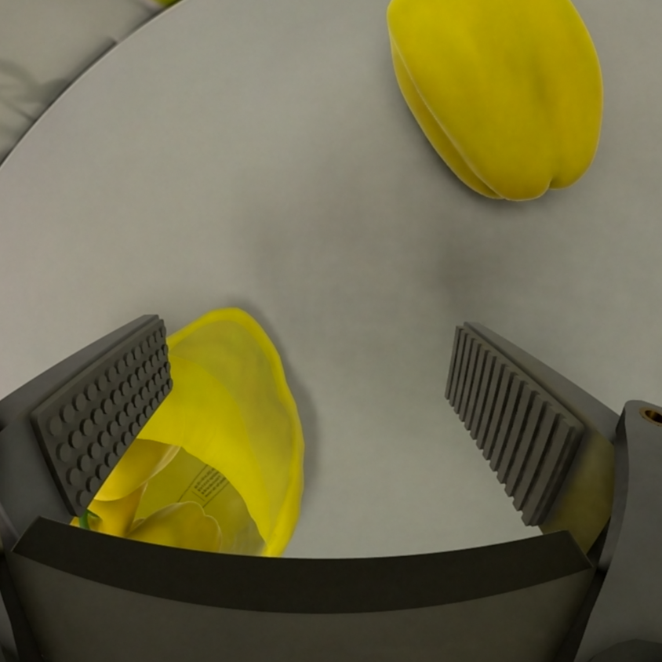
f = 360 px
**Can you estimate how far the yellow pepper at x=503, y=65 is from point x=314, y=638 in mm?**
About 121 millimetres

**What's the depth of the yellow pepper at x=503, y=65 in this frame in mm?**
About 73 millimetres

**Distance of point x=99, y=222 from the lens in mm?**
About 190 millimetres

